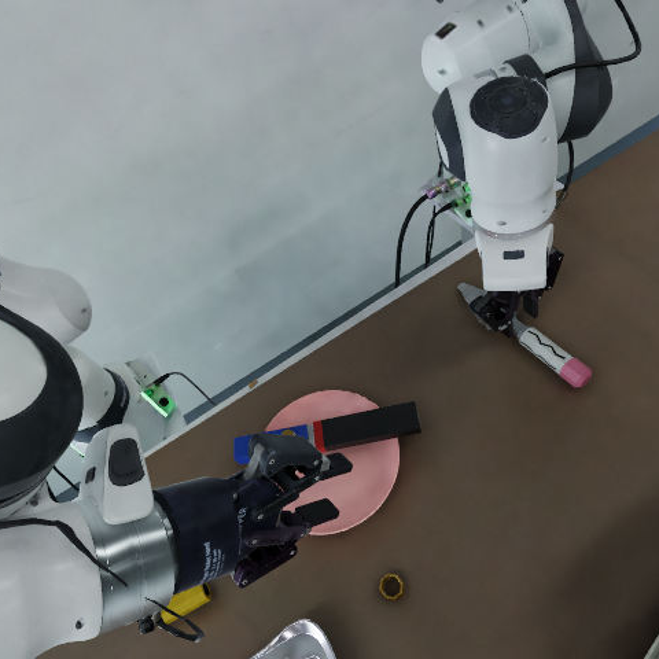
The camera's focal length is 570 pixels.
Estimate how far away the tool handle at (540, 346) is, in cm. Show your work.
Real size ≈ 6.7 cm
Edge pixels: (523, 333), (564, 364)
Size in pixels = sqrt((564 - 523)^2 + (364 - 333)^2) = 51 px
Depth = focal length * real size / size in pixels = 570 * 6.7 / 51 = 74.9 cm
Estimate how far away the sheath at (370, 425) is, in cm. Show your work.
Real size ≈ 13.8 cm
Edge pixels: (314, 437), (418, 416)
Size in pixels = sqrt((418 - 314)^2 + (437 - 416)^2) = 106 px
Depth = focal length * real size / size in pixels = 570 * 13.8 / 106 = 74.2 cm
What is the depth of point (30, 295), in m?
0.697
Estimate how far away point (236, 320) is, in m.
1.637
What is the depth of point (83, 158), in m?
1.126
